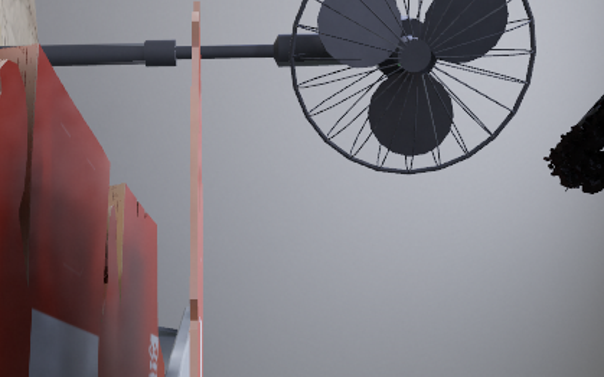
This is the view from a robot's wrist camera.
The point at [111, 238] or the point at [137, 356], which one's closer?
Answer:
The point at [111, 238].
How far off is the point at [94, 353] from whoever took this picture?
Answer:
Approx. 38 centimetres.
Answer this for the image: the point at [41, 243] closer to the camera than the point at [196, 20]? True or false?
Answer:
False.
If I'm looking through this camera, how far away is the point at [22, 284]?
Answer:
Approx. 28 centimetres.
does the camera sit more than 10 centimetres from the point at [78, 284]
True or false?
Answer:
True.
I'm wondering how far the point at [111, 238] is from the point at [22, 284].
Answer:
Approx. 15 centimetres.
